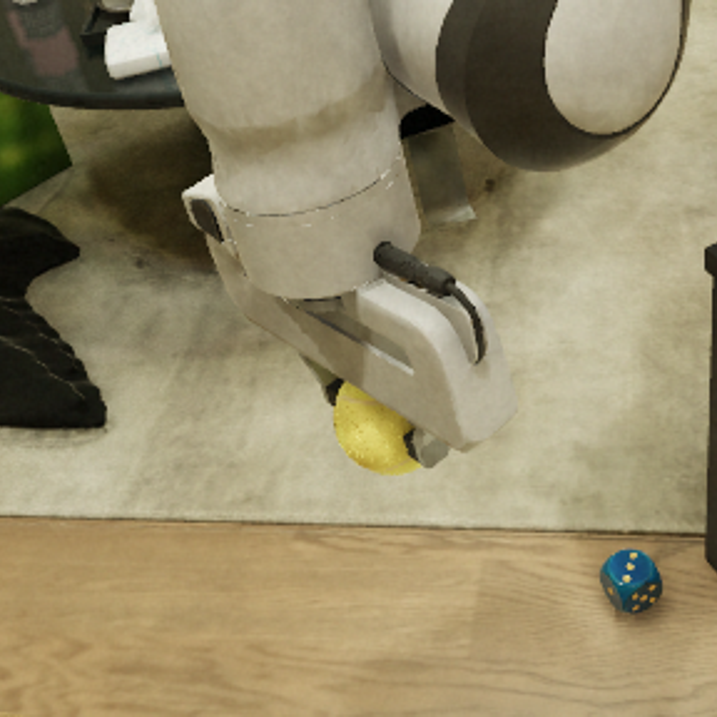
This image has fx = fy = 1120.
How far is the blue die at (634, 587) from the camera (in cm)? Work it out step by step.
Physical span ≈ 6.6 cm
Opposite edges: (617, 552), (645, 609)
Span in the image = √((645 − 617)² + (609 − 552)²) = 64 px
Depth = focal length × physical span / span in the image = 1120 × 6.6 / 64 = 115.5 cm
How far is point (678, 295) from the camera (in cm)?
153.2
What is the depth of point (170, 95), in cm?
131.7
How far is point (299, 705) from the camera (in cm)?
117.4
